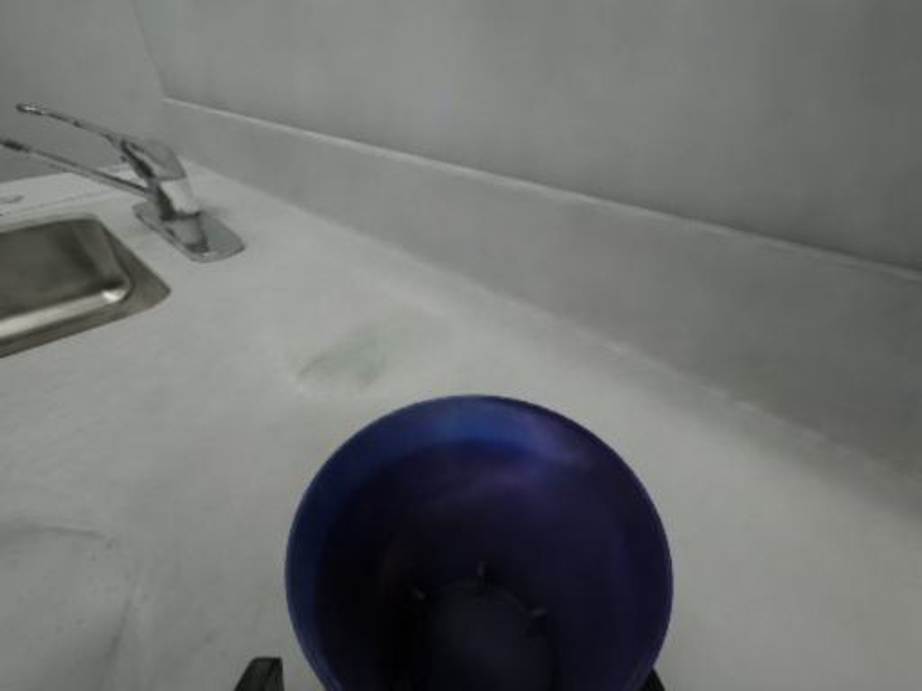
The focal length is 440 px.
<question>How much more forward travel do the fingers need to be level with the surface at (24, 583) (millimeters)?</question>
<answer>Still 65 millimeters.</answer>
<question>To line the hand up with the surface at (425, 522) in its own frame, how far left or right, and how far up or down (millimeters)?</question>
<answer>The alignment correction needed for the surface at (425, 522) in the tool frame is 8 millimeters left and 27 millimeters up.</answer>
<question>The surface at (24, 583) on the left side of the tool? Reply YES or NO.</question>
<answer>YES</answer>
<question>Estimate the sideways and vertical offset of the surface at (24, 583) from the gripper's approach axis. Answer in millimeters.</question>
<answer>To center the surface at (24, 583) on the tool axis, the gripper moves 188 millimeters left and 27 millimeters down.</answer>
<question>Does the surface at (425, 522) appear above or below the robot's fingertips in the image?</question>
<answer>The surface at (425, 522) appears above the robot's fingertips in the image.</answer>
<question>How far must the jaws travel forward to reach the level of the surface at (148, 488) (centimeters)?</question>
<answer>Roughly 10.9 centimeters ahead of the tips.</answer>
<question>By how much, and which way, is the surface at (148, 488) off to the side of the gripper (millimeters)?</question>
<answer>163 millimeters left to line up with the surface at (148, 488).</answer>
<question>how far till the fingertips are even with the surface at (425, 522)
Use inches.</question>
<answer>Looks like 0.8 inches.</answer>
